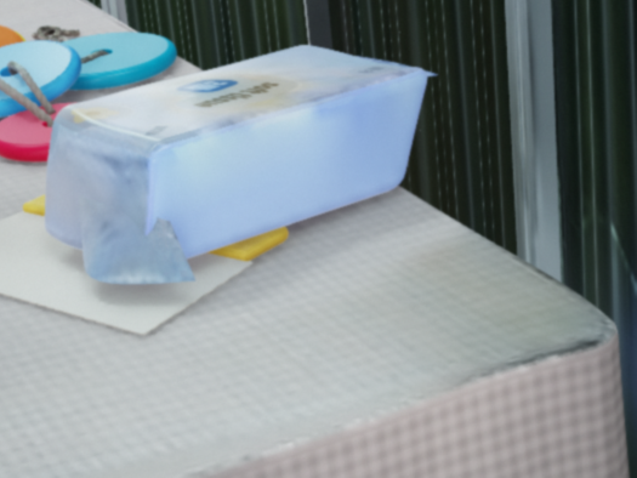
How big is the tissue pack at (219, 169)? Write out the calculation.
Actual size ~ 23.9 cm
Opposite edges: (45, 214), (417, 120)
Size in the image = sqrt((417 - 45)**2 + (214 - 120)**2) = 384 px
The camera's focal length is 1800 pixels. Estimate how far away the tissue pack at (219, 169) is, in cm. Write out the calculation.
Depth = focal length * actual size / size in the image = 1800 * 23.9 / 384 = 112.0 cm
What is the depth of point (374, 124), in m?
1.10
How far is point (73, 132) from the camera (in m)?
1.06
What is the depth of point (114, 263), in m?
1.01
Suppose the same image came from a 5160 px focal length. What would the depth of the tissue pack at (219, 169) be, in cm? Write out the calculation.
Depth = focal length * actual size / size in the image = 5160 * 23.9 / 384 = 321.2 cm
